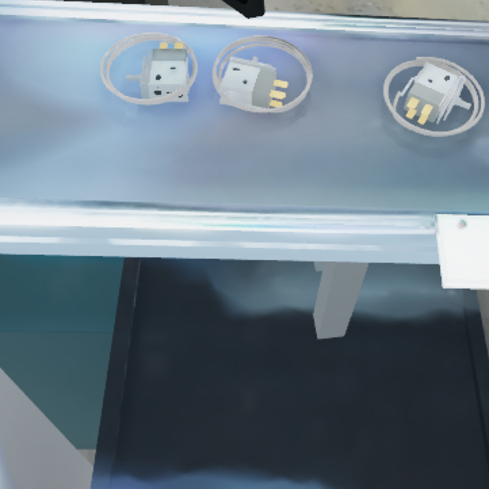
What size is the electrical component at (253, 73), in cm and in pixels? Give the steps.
Real size ≈ 8.4 cm
Edge pixels: (212, 73), (311, 73)
Size in pixels = 311 - 212 = 99 px
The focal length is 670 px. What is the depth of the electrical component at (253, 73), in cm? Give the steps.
Distance = focal length · real size / size in pixels = 670 · 8.4 / 99 = 56.8 cm
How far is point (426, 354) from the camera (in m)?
0.721
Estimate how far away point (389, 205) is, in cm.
51.8
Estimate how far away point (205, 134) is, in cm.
54.5
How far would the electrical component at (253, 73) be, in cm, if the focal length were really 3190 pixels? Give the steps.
Distance = focal length · real size / size in pixels = 3190 · 8.4 / 99 = 270.7 cm
